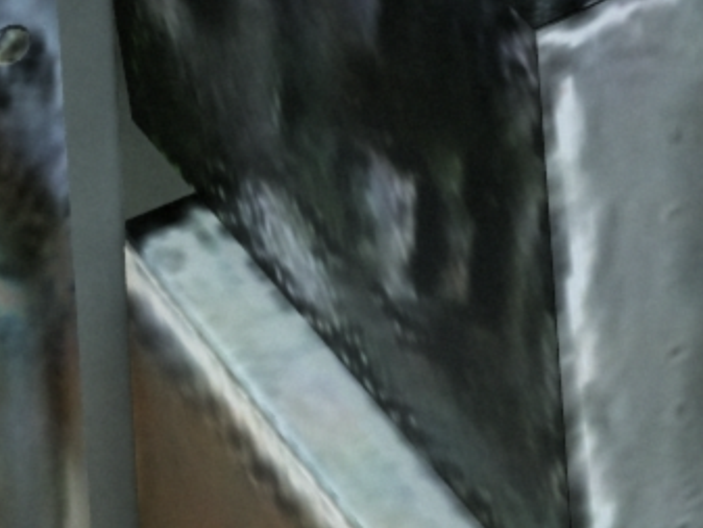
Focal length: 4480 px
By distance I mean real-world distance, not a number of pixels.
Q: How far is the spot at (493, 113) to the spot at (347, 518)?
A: 8.8 centimeters
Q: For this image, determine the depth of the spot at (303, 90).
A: 56.0 centimeters
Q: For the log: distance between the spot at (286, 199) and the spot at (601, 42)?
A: 10.2 centimeters
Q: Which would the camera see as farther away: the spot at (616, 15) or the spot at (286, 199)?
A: the spot at (286, 199)
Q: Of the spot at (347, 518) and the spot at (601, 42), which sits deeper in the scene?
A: the spot at (347, 518)
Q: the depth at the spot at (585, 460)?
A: 53.9 centimeters
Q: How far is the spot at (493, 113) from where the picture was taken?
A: 50.7 centimeters
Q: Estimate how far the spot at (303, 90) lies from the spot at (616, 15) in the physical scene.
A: 7.9 centimeters
